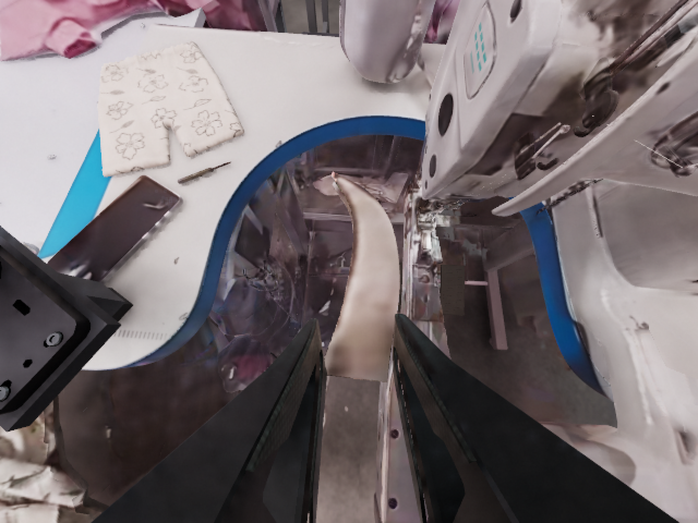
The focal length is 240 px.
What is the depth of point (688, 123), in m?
0.098
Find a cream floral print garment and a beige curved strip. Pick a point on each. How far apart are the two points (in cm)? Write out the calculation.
Cream floral print garment: pixel (187, 90), depth: about 38.9 cm
Beige curved strip: pixel (350, 354), depth: about 9.8 cm
Gap across the image: about 40.5 cm
Depth gap = 38.9 - 9.8 = 29.1 cm
Total distance = sqrt(gap across the image^2 + depth gap^2) = sqrt(40.5^2 + 29.1^2) = 49.9 cm
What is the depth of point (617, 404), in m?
0.265
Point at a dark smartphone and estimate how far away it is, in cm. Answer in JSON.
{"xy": [116, 220], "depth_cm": 31.8}
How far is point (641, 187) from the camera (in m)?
0.243
